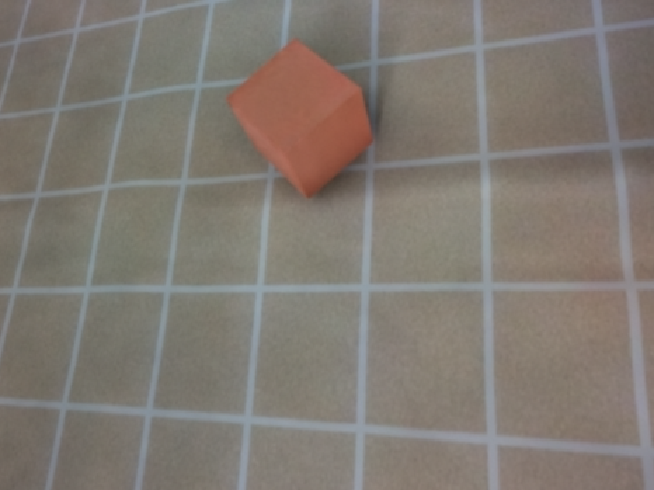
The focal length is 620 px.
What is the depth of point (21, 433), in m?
0.246
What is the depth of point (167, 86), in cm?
28.2
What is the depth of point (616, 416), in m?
0.174
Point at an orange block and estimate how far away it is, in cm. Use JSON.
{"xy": [317, 132], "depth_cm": 20.8}
